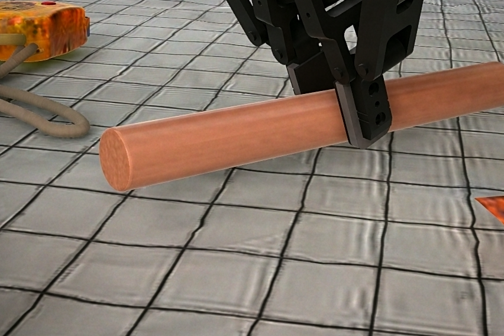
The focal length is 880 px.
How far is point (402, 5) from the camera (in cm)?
35.1
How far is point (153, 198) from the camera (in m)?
0.40
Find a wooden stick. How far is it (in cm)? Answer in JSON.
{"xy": [212, 144], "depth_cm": 36.4}
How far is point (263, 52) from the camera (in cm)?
69.3
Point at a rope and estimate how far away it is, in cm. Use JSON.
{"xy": [48, 127], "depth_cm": 46.4}
